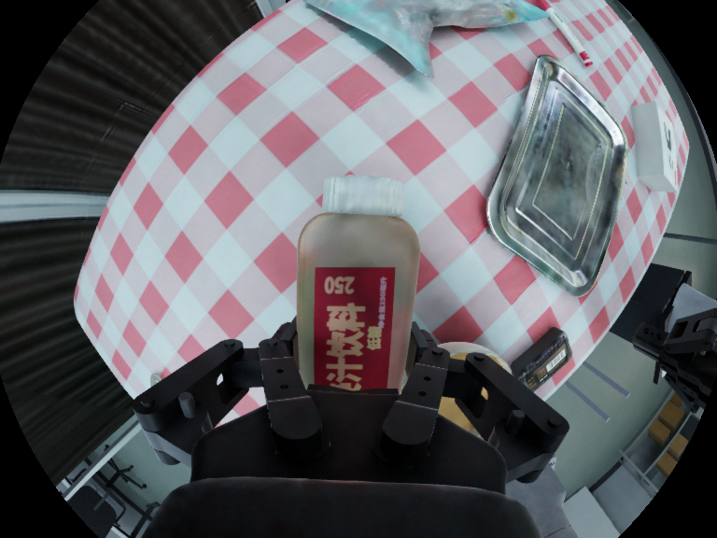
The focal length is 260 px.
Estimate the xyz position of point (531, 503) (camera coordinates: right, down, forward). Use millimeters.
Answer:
(240, 326, 189)

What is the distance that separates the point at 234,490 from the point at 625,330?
2.456 feet

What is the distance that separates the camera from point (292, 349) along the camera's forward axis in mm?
113

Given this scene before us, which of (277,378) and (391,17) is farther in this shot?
(391,17)

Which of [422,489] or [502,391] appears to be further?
[502,391]

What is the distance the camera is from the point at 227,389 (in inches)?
3.72

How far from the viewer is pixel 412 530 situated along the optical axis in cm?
1.5

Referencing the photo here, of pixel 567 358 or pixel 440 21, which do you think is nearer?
pixel 440 21

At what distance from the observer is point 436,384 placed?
74 millimetres

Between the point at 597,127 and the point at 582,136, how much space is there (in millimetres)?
47

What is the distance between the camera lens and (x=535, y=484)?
0.713ft

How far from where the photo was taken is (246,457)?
0.150 ft

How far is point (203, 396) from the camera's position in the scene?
0.072 m

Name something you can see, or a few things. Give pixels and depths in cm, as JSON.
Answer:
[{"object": "black bottle", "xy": [557, 355], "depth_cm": 20.9}, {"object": "silver metal tray", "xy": [542, 160], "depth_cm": 20.1}]

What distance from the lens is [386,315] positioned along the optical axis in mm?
117

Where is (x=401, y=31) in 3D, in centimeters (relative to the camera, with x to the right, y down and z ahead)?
(3.7, -20.1, 14.9)

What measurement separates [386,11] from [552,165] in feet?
0.730

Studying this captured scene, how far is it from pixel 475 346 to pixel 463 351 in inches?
0.62
